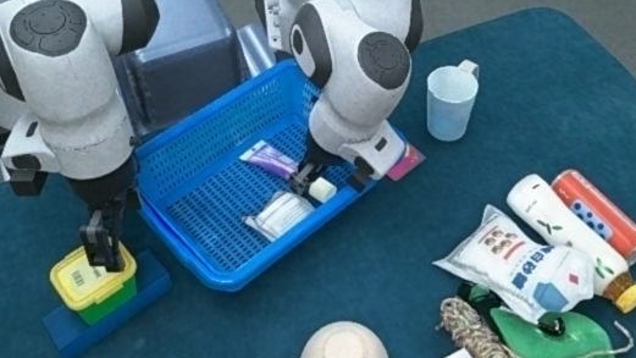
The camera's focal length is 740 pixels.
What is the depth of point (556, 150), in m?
1.201
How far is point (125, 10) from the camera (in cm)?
79.0
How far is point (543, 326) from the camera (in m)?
0.955
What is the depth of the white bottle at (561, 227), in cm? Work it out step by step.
True size ≈ 20.3 cm
Edge pixels: (517, 182), (624, 291)
Apparent size = √((624 − 517)² + (291 − 182)²) = 153 px
Distance from the camera = focal length × true size / apparent size = 740 × 20.3 / 153 = 98.2 cm
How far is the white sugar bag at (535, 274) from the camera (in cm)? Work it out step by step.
True size ≈ 17.1 cm
Edge pixels: (471, 235), (579, 301)
Apparent size = √((579 − 471)² + (301 − 235)²) = 127 px
Distance from the camera = focal length × true size / apparent size = 740 × 17.1 / 127 = 99.6 cm
